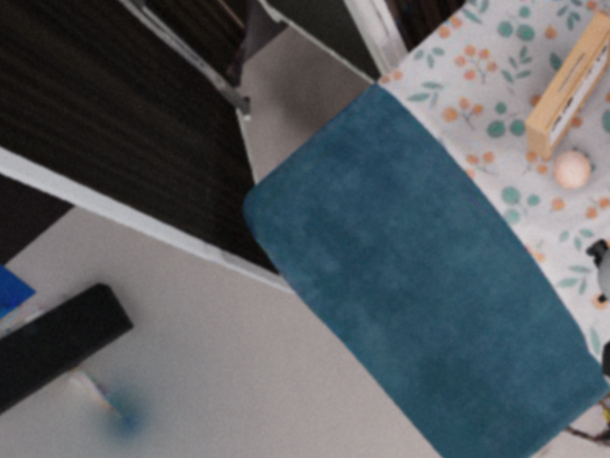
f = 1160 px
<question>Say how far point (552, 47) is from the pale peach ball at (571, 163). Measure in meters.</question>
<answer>About 0.24 metres.</answer>
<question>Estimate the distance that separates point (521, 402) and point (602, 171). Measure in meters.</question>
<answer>About 0.44 metres.</answer>
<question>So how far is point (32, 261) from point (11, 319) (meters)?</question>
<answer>About 0.16 metres.</answer>
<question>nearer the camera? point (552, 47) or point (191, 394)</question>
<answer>Point (552, 47).</answer>
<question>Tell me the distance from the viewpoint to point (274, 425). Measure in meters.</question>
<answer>About 2.89 metres.</answer>
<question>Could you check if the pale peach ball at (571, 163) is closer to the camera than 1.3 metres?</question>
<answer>No.</answer>
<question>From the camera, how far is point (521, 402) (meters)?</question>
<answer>About 2.05 metres.</answer>
